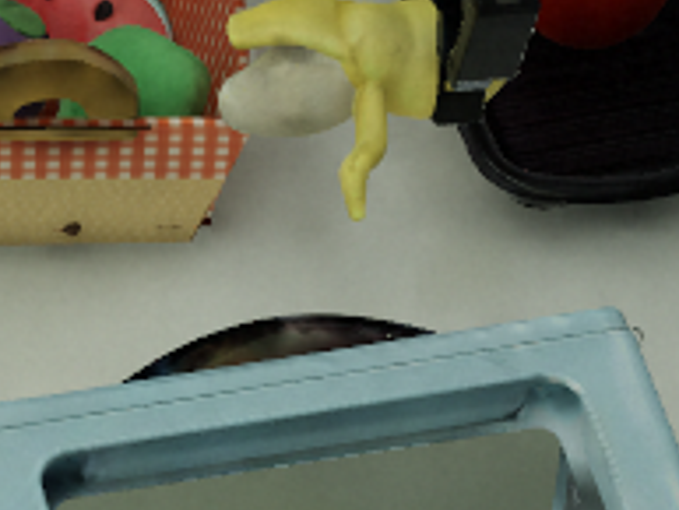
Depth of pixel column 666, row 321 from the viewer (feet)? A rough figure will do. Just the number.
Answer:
7
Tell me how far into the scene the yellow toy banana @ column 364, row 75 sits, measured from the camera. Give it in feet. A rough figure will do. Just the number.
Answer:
6
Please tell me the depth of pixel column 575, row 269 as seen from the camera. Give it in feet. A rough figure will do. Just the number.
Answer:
7
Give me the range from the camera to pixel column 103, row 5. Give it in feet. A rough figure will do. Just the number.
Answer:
7
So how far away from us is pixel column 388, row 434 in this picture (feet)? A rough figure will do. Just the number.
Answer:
6
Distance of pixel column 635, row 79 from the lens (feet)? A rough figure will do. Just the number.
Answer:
7
